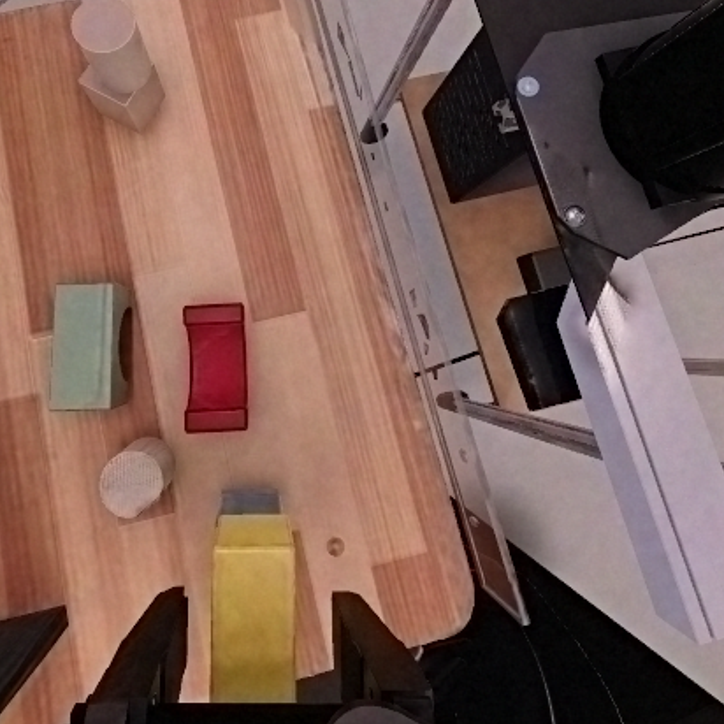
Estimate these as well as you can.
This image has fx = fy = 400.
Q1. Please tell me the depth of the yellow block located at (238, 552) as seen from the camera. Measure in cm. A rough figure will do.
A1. 15 centimeters.

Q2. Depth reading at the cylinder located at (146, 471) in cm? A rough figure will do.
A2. 17 centimeters.

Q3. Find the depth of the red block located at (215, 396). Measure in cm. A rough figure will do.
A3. 19 centimeters.

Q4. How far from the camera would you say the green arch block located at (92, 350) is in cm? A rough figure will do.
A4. 16 centimeters.

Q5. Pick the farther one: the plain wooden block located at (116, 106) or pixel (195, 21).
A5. Pixel (195, 21).

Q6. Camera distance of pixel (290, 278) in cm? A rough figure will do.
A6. 22 centimeters.

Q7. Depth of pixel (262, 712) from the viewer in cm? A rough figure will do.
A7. 12 centimeters.

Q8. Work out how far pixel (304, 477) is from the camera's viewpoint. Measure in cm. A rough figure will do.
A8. 22 centimeters.

